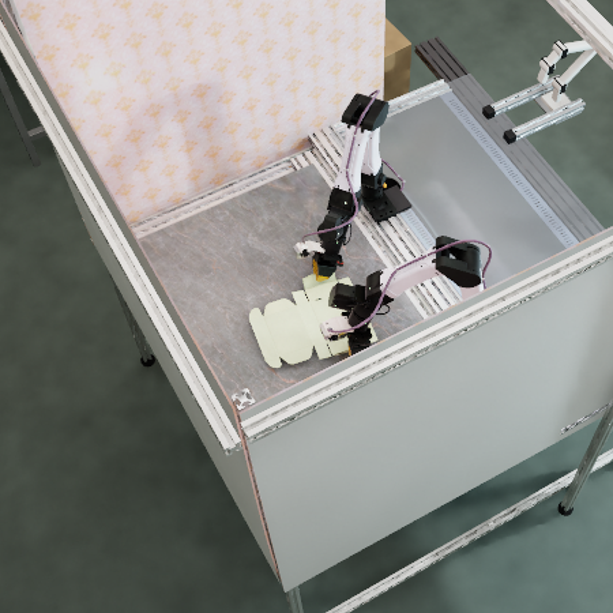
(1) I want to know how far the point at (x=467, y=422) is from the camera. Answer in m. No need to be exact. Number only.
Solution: 2.2
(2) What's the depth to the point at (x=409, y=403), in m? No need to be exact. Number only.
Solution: 1.9
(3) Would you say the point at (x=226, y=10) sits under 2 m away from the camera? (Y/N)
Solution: N
